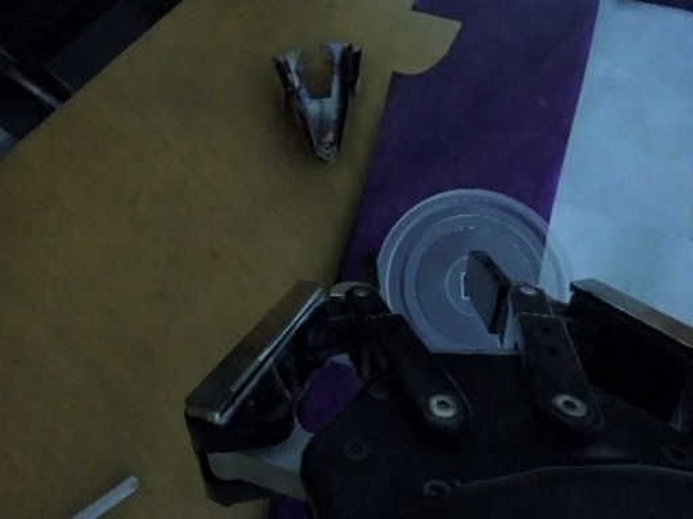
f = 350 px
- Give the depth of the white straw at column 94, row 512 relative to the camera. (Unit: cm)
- about 16.7 centimetres
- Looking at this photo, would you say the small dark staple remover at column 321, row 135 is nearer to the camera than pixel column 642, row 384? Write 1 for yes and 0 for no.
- 0
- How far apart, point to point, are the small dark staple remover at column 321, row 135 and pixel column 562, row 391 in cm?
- about 15.3 centimetres
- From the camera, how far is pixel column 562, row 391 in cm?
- about 7.7 centimetres
